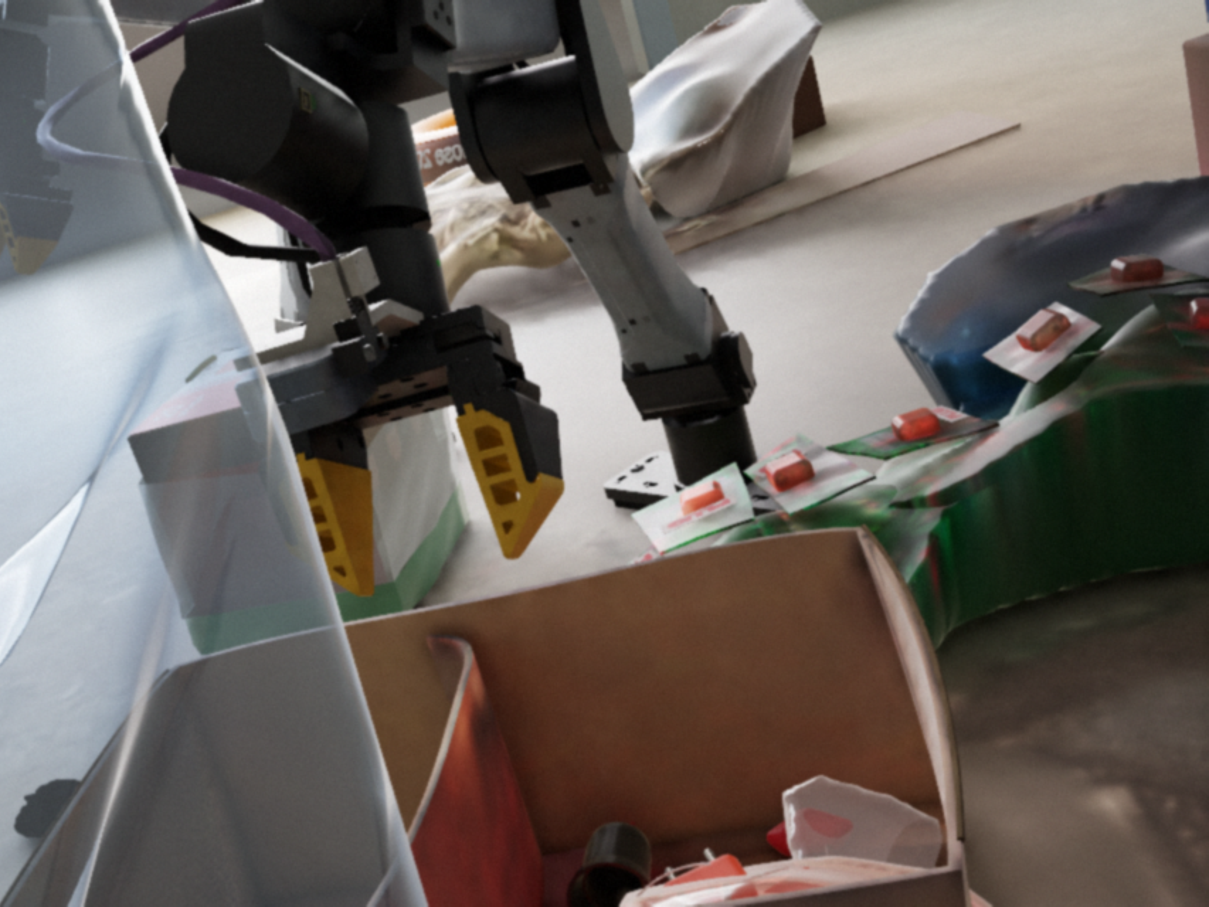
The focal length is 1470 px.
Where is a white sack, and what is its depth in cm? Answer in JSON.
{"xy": [716, 128], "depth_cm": 186.4}
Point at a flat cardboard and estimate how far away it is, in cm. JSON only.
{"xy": [873, 167], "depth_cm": 200.1}
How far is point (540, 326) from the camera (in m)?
1.766
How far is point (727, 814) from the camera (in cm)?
74.5
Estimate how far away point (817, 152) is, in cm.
222.4
